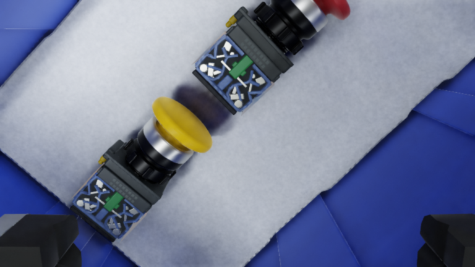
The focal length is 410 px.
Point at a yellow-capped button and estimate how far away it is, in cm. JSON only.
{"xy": [124, 203], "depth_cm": 21.6}
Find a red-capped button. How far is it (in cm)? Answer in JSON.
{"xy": [276, 29], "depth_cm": 19.5}
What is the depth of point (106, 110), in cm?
23.6
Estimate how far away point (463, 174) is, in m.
0.161
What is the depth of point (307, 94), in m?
0.233
